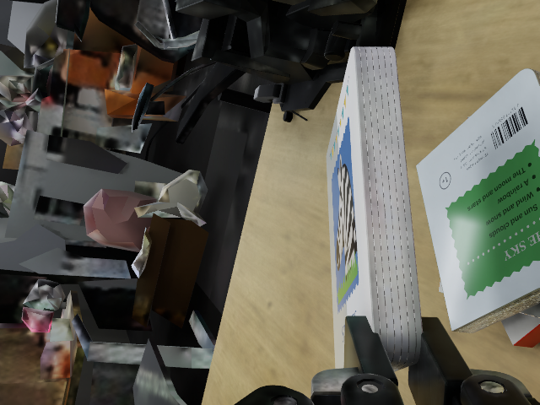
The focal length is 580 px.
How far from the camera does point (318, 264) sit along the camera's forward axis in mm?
505

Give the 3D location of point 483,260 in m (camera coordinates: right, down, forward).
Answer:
(0.101, 0.027, 0.275)

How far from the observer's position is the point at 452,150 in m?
0.310

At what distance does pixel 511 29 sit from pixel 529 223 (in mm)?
145

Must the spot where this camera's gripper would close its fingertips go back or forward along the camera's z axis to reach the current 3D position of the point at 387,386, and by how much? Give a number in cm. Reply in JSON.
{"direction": "back", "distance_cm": 4.6}

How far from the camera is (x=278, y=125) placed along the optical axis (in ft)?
2.129

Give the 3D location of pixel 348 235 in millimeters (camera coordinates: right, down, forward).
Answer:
(26, 11, 196)

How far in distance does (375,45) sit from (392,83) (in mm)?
288

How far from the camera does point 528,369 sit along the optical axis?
0.289 meters

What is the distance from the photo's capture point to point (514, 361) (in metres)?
0.298

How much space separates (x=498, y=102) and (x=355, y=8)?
14.7 cm

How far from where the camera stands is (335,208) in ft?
0.757

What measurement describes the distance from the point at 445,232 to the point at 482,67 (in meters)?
0.121

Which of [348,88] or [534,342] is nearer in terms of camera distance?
[348,88]

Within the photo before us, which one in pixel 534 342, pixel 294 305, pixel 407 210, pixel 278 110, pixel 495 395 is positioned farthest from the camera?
pixel 278 110

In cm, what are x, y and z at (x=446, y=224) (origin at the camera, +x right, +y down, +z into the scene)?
(9.2, 1.2, 30.4)

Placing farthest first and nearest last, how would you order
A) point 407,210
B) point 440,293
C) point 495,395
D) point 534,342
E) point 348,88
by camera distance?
point 440,293 → point 534,342 → point 348,88 → point 407,210 → point 495,395

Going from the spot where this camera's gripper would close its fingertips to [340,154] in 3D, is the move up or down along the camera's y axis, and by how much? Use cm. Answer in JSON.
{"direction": "up", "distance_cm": 5.9}

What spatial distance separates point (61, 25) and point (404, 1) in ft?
4.776

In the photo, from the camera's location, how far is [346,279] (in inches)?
7.87

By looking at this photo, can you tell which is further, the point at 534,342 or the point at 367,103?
the point at 534,342

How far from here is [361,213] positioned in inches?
6.65

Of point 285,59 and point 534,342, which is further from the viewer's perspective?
point 285,59

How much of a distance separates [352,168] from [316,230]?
33.5cm

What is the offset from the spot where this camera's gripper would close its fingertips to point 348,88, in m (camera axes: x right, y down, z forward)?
(-0.008, -0.079, 0.029)

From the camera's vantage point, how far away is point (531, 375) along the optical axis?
287 millimetres

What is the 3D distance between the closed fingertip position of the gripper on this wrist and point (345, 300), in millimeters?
39
